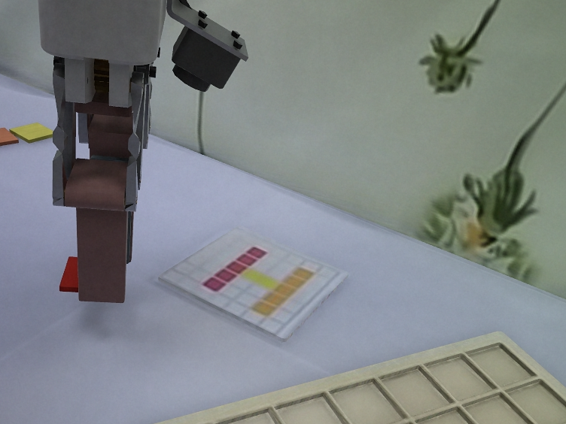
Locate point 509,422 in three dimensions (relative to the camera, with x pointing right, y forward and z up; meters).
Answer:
(0.109, 0.300, -0.102)

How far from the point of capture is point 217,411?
0.274 metres

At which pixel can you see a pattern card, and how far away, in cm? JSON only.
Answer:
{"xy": [269, 304], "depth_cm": 35.1}

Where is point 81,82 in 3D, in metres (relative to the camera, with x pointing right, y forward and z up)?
(-0.072, 0.221, 0.046)

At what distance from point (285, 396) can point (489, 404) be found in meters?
0.104

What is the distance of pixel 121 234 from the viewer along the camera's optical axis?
10.78 inches

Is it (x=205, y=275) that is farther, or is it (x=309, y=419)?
(x=205, y=275)

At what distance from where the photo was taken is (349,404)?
294 mm

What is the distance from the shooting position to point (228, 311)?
1.117 feet

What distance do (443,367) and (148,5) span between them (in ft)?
0.761

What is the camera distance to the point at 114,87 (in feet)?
0.733

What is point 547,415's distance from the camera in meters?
0.308

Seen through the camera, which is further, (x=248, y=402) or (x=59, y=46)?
(x=248, y=402)

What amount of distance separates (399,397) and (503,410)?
0.173 ft

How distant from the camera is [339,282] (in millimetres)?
382

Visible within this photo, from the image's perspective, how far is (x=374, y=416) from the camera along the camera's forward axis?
0.952ft

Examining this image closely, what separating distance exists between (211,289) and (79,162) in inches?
4.99

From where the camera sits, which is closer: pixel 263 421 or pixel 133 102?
pixel 133 102
